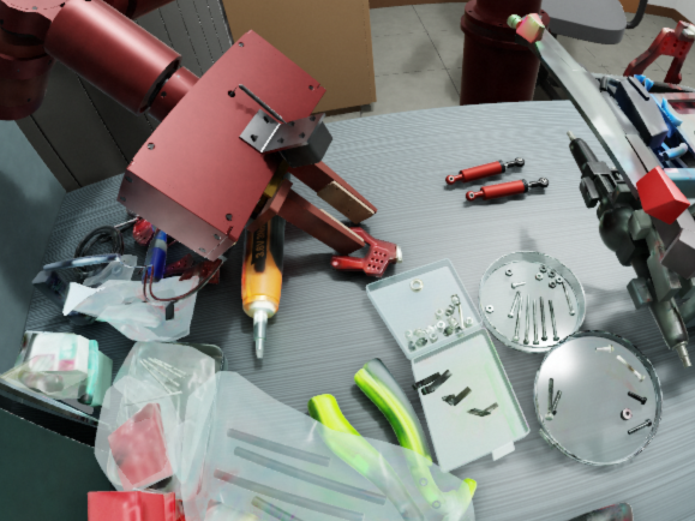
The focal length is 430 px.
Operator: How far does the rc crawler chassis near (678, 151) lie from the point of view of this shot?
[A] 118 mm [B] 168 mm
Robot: [A] 118 mm
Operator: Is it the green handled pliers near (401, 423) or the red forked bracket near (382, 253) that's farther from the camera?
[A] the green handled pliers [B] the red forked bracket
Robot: [B] the red forked bracket
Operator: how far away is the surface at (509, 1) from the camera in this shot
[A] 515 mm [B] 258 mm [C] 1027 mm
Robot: [A] 515 mm
